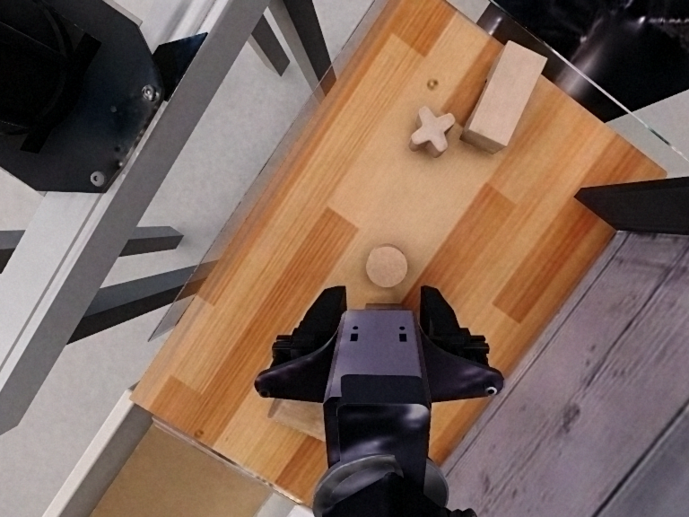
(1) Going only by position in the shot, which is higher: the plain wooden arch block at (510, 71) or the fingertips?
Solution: the plain wooden arch block at (510, 71)
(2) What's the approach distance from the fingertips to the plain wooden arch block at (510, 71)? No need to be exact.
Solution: 7 cm
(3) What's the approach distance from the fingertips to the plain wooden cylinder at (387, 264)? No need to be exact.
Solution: 4 cm
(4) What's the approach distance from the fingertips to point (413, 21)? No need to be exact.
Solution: 11 cm
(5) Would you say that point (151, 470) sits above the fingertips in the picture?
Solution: no
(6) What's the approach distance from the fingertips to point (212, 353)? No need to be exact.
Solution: 4 cm
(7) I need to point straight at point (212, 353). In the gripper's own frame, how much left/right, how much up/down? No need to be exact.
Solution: 13 cm to the left, then 7 cm down
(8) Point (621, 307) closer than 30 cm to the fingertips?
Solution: yes
